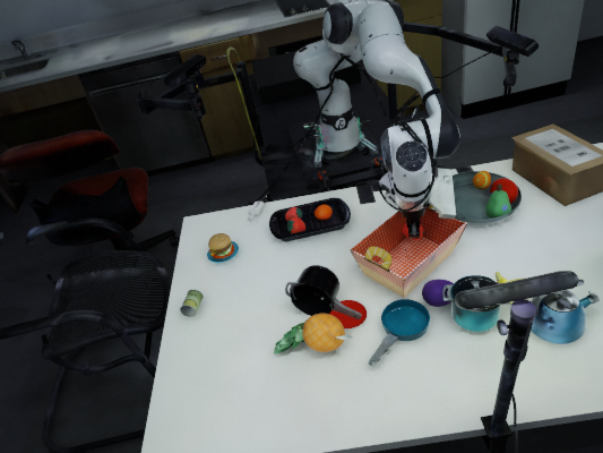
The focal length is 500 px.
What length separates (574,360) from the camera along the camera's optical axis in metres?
1.074

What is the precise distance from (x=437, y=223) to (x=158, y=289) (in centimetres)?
115.3

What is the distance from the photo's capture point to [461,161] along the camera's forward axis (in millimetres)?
3079

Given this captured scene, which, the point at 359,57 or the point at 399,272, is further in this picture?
the point at 359,57

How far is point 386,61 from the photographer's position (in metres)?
1.193

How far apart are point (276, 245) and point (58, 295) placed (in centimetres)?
104.2

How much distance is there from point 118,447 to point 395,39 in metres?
1.776

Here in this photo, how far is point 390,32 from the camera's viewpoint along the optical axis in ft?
3.934

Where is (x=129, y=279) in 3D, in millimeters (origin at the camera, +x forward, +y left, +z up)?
(2001, 693, -212)

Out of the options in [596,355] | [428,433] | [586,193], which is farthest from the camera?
[586,193]

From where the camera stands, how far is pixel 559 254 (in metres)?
1.319

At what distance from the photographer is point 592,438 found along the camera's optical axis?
5.524 ft

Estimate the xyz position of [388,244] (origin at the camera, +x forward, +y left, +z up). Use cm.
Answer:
(140.6, -24.5, -4.9)

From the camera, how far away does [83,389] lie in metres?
2.189

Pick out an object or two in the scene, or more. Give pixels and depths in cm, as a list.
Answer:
- teal frying pan (401,319): 123.2 cm
- green plush fruit (500,208): 141.3 cm
- black office chair (126,307): 187.5 cm
- orange pineapple (316,328): 115.8 cm
- cardboard box (561,165): 142.6 cm

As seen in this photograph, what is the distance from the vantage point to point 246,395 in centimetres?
113.7

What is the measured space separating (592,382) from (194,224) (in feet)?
3.978

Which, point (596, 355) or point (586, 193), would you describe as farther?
point (586, 193)
